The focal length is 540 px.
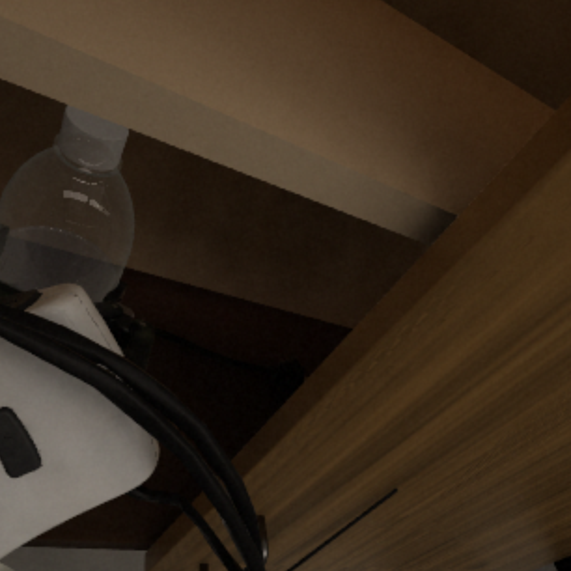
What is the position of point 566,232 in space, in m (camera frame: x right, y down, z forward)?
(0.102, -0.017, 0.202)

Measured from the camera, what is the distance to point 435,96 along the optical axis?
14.05 inches

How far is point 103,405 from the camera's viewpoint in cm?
14.6

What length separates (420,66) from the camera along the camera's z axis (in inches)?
15.38

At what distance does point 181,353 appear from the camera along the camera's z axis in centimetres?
58.5

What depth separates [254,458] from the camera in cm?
30.5

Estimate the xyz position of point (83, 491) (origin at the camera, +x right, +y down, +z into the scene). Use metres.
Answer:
(-0.060, 0.061, 0.150)

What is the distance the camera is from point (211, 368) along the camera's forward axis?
59.2 centimetres

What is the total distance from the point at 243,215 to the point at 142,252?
12.5cm

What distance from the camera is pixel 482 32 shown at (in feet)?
1.664

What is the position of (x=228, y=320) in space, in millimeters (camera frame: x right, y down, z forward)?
(-71, 48, 660)

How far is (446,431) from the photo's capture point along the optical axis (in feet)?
1.002

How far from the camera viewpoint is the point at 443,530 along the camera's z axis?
0.440 metres
